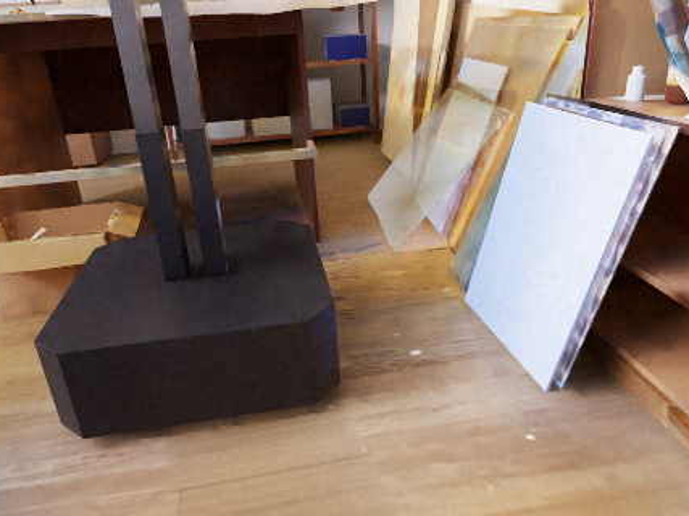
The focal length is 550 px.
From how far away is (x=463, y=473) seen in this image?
102.9cm

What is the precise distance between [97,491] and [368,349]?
685mm

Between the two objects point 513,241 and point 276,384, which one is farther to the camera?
point 513,241

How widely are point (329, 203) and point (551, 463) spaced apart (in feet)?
5.537

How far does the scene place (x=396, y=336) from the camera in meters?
1.474

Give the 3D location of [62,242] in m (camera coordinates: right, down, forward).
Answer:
(-0.826, -0.045, 1.613)

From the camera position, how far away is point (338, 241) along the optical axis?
2.116 m

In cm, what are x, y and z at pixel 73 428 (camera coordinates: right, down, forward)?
(-56.1, 35.2, 114.2)

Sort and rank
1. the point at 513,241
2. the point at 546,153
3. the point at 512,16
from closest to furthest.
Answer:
the point at 546,153 < the point at 513,241 < the point at 512,16

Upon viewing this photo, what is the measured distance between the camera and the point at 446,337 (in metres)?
1.454

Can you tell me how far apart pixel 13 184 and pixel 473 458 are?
1.549 meters

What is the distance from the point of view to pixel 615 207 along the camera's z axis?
42.79 inches

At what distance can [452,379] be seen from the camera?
4.228ft

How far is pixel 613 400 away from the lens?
1191 millimetres

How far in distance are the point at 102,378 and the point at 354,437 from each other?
514mm

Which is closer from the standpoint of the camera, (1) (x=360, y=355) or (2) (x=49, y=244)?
(1) (x=360, y=355)

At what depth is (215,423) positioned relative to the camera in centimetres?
119.5
